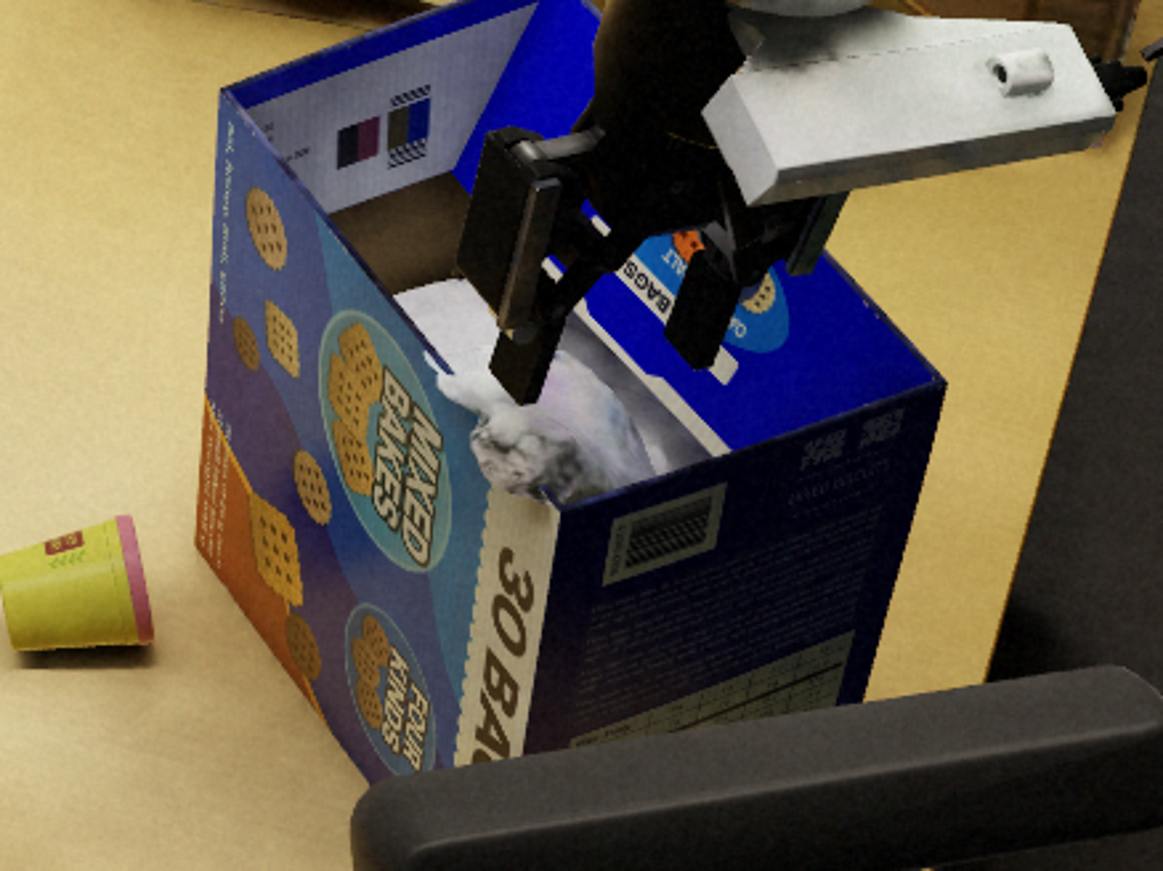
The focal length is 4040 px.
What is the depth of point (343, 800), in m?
1.550
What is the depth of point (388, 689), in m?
1.515
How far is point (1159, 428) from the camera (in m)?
2.834
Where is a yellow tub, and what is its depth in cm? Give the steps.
Position in the image: (67, 596)
Edge pixels: (3, 605), (126, 580)
Size in pixels = sqrt((126 - 3)^2 + (605 - 580)^2) = 126 px
Real size ≈ 4.9 cm
Distance from the camera = focal length * real size / size in pixels = 4040 * 4.9 / 126 = 157.1 cm
